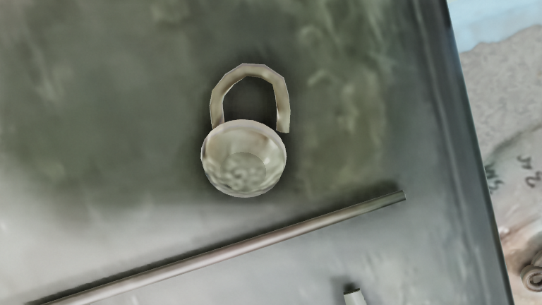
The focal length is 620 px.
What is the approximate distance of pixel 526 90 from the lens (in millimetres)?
253

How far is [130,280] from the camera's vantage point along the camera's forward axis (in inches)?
7.04

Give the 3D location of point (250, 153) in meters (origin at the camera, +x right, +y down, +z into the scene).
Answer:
(-0.005, 0.000, 0.154)

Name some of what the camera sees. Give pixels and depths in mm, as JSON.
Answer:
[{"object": "long rod", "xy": [276, 236], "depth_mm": 173}]

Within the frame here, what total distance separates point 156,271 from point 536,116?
17.1 centimetres

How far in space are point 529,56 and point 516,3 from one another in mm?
23

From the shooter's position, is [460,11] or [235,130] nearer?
[235,130]

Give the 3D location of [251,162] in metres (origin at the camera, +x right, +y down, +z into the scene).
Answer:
(-0.005, 0.002, 0.155)

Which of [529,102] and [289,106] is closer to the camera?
[289,106]

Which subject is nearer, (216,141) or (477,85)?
(216,141)

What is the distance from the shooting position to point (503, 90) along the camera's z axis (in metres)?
0.253

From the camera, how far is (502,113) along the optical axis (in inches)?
10.10

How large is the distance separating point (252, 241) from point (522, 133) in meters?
0.144

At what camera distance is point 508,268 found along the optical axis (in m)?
0.282

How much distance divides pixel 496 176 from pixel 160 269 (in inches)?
6.23

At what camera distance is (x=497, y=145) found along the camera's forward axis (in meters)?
0.262

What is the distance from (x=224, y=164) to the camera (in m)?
0.156

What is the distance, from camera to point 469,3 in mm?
232
